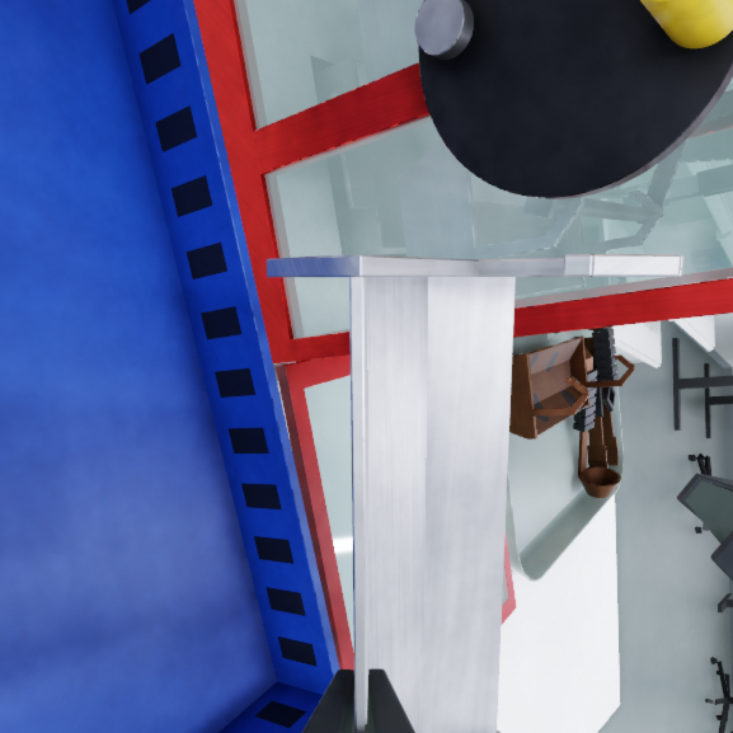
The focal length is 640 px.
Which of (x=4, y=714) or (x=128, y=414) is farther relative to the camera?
(x=128, y=414)

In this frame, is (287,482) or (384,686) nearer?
(384,686)

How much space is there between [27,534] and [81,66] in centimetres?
13.6

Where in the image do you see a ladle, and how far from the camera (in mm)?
(596, 488), 504 mm

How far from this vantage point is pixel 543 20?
15.5cm

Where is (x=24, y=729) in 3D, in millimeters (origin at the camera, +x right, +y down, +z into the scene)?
(-90, 97, 164)

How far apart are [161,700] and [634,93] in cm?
21.4

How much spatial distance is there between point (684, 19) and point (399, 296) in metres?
0.072

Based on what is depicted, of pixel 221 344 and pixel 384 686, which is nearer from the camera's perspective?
pixel 384 686

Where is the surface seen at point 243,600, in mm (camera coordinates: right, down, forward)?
(-45, 86, 227)

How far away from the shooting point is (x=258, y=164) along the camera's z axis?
226mm

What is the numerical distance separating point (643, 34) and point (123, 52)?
0.153 meters

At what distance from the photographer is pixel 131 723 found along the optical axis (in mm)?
187

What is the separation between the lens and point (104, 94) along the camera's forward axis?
203mm

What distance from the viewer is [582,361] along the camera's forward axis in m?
0.481

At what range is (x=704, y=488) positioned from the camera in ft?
0.780

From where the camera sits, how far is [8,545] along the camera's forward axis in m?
0.166

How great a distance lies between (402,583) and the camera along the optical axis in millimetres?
125
